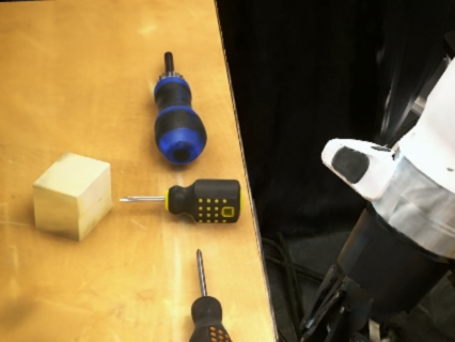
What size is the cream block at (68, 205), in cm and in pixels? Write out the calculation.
Real size ≈ 6.8 cm
Edges: (60, 236), (83, 156)
Size in pixels = √((83 − 60)² + (236 − 156)²) = 83 px
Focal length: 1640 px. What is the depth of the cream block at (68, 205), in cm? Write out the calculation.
Depth = focal length × real size / size in pixels = 1640 × 6.8 / 83 = 134.4 cm
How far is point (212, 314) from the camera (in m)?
1.19
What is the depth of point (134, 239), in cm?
130.3
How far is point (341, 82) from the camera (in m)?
2.75
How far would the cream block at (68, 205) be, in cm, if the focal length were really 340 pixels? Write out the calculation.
Depth = focal length × real size / size in pixels = 340 × 6.8 / 83 = 27.9 cm
